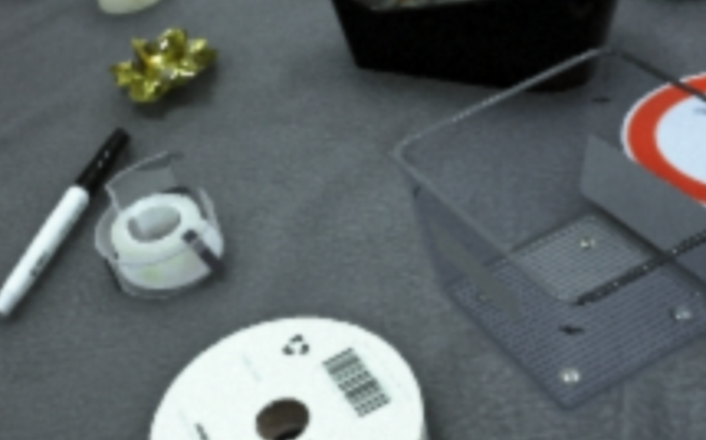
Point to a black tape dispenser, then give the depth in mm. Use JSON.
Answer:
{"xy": [467, 41], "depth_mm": 452}

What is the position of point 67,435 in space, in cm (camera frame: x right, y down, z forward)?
(-11.8, 8.8, 32.6)

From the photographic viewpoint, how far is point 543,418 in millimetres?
304

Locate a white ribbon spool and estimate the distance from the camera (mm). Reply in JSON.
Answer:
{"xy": [307, 385], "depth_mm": 303}

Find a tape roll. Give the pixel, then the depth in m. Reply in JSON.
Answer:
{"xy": [175, 244], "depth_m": 0.374}

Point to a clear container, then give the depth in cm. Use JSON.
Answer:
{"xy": [605, 238], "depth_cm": 36.4}

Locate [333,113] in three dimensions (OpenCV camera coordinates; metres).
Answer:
(-0.013, -0.058, 0.475)

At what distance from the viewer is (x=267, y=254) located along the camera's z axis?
391 millimetres

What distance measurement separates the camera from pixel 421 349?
33.6cm

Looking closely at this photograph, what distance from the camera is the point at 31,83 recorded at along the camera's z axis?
0.56 meters

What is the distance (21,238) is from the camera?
43.2cm

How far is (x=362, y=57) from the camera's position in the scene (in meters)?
0.49

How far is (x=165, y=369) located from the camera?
0.35m

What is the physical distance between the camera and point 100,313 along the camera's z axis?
0.38 meters
